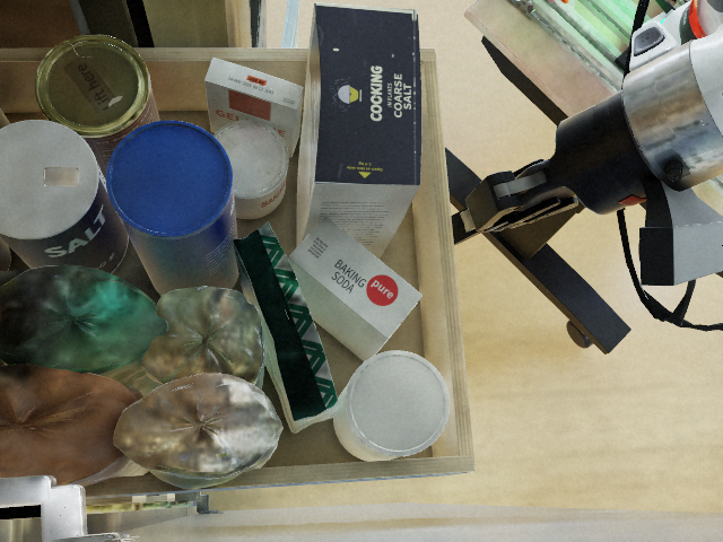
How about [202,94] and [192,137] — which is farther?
[202,94]

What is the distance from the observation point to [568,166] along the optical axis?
0.59 m

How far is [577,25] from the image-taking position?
1.28 meters

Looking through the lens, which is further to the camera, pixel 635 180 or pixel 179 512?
pixel 179 512

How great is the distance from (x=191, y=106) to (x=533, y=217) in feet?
0.98

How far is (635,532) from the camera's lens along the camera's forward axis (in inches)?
14.47

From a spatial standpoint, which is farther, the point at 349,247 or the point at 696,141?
the point at 349,247

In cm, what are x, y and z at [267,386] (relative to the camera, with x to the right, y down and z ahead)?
(-7.5, 9.1, 68.1)

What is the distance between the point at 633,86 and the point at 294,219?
0.29 metres

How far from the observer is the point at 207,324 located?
538 millimetres

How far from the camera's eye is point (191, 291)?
54.3 cm

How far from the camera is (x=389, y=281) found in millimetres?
593

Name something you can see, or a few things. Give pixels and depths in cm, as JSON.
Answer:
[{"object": "translucent bag", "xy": [220, 315], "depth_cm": 54.4}, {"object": "white tub", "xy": [406, 393], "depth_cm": 57.9}, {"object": "plastic bag", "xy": [226, 418], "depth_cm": 53.1}, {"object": "baking soda box", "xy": [356, 295], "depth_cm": 58.8}, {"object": "salt box", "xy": [338, 140], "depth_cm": 55.5}, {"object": "blue canister", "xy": [149, 189], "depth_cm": 51.0}]

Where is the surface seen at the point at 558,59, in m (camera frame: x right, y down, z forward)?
(0.296, -0.318, 1.293)

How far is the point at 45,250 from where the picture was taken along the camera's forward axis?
0.58 metres

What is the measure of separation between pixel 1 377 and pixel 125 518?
32.2 centimetres

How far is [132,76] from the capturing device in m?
0.60

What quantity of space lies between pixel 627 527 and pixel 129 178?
33.3cm
